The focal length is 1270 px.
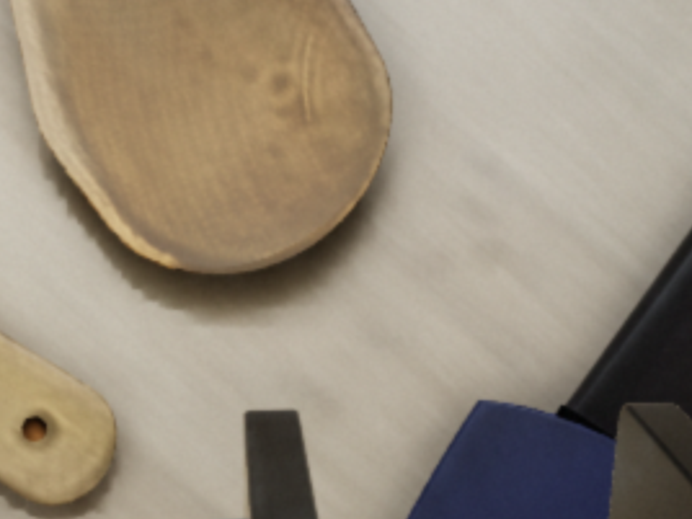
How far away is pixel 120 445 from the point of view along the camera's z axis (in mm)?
281

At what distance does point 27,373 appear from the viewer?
27.4 centimetres

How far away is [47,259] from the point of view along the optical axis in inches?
11.04

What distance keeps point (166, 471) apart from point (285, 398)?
0.031 meters

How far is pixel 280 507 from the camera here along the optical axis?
13.7 centimetres

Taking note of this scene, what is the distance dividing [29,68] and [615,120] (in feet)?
0.428

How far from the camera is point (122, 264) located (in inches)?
11.12

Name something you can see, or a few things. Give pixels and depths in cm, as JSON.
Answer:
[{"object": "wooden spoon", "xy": [210, 68], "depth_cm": 28.1}]

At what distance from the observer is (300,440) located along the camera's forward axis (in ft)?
0.507

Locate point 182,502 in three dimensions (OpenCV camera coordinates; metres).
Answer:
(-0.037, 0.055, 0.282)

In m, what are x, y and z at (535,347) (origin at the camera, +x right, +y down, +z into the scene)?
(0.042, 0.020, 0.292)

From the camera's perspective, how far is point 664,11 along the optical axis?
298 mm

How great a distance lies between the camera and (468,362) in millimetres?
291
